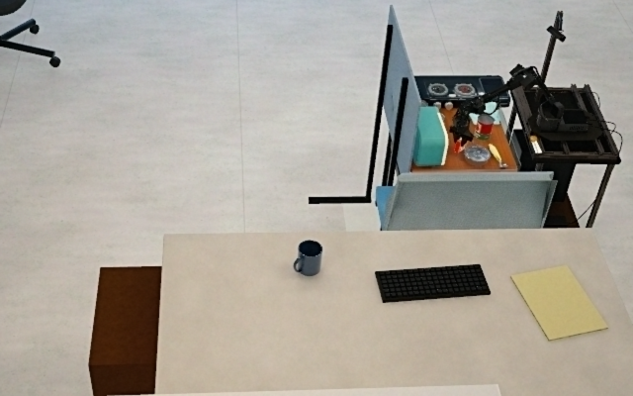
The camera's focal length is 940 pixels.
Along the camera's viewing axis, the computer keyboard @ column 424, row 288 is 9.9 feet out.
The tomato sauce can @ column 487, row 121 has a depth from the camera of 12.0 feet.
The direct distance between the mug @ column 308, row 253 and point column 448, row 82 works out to 4.0 feet.
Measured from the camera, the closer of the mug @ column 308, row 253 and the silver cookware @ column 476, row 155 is the mug.
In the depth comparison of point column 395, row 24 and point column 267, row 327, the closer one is point column 267, row 327.
